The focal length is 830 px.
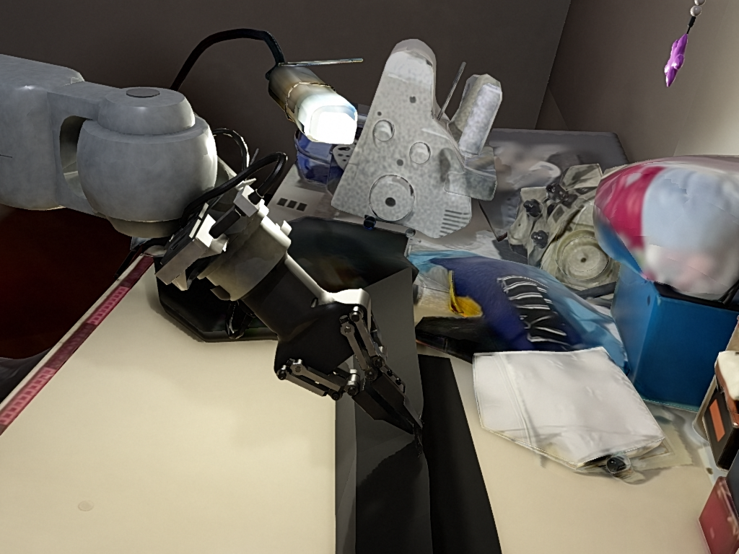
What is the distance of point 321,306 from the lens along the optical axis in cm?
61.1

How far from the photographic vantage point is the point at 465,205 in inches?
50.19

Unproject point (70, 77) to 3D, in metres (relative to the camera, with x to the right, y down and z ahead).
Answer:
(-0.212, -0.141, 0.587)

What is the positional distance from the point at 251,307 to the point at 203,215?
8.5 centimetres

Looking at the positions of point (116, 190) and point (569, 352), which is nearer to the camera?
point (116, 190)

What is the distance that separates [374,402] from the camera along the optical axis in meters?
0.645

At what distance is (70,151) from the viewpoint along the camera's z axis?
23.29 inches

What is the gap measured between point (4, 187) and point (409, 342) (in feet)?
1.258

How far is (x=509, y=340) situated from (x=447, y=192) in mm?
351

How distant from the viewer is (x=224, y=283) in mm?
585

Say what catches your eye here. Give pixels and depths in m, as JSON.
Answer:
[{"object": "light grey machine", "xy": [453, 159], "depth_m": 1.248}, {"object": "black box", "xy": [720, 441], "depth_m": 0.829}, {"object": "folded white cloth", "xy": [574, 405], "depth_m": 0.890}]

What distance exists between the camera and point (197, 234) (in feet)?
1.742

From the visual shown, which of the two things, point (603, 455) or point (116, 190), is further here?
point (603, 455)

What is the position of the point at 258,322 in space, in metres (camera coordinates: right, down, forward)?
(-0.128, 0.053, 0.952)

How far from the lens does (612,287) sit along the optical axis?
1.194m

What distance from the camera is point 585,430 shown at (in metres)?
0.872

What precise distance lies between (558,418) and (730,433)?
0.550 feet

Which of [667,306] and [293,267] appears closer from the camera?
[293,267]
